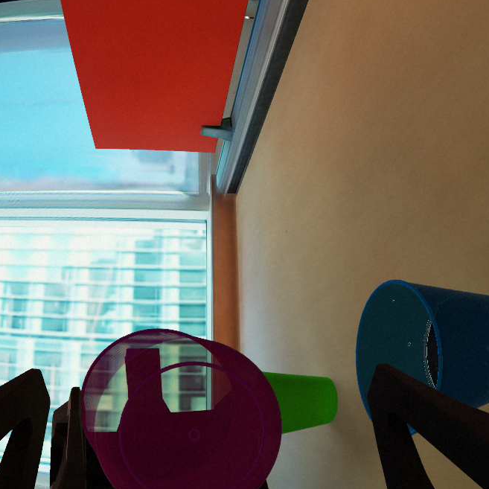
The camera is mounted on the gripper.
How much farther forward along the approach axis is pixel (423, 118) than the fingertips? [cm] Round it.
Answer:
19 centimeters
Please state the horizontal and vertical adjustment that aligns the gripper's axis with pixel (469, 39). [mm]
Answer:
right by 173 millimeters, up by 128 millimeters
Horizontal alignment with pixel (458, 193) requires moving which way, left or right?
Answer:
right
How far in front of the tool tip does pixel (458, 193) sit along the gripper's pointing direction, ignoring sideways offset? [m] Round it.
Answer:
0.14 meters
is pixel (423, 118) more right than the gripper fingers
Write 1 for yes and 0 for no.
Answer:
1
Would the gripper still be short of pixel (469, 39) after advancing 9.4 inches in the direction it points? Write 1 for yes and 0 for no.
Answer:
0
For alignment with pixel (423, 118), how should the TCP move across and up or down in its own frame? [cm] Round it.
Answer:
right by 17 centimeters, up by 7 centimeters
